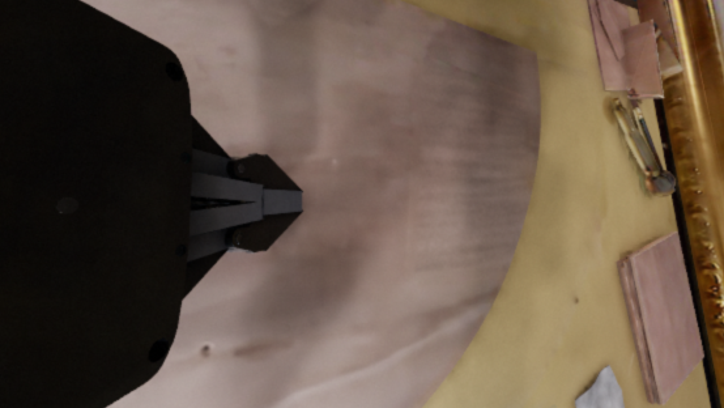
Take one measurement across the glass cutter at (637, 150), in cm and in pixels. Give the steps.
Actual size ≈ 13.5 cm
Edges: (613, 111), (665, 195)
Apparent size = √((665 - 613)² + (195 - 111)²) = 99 px
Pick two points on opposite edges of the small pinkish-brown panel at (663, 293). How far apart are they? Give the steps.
Actual size ≈ 17.8 cm
Edges: (653, 243), (682, 381)
Apparent size = √((682 - 653)² + (381 - 243)²) = 141 px
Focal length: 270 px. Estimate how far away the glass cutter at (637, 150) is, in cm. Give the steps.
Distance from the camera = focal length × actual size / apparent size = 270 × 13.5 / 99 = 36.8 cm
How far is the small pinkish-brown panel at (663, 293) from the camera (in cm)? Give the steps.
Distance from the camera = focal length × actual size / apparent size = 270 × 17.8 / 141 = 34.1 cm
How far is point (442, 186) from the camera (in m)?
0.231
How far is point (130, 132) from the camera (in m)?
0.059
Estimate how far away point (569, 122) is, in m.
0.328
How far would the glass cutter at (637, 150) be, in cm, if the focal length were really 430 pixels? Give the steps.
Distance from the camera = focal length × actual size / apparent size = 430 × 13.5 / 99 = 58.6 cm
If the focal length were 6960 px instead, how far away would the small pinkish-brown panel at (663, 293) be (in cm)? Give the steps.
Distance from the camera = focal length × actual size / apparent size = 6960 × 17.8 / 141 = 878.6 cm
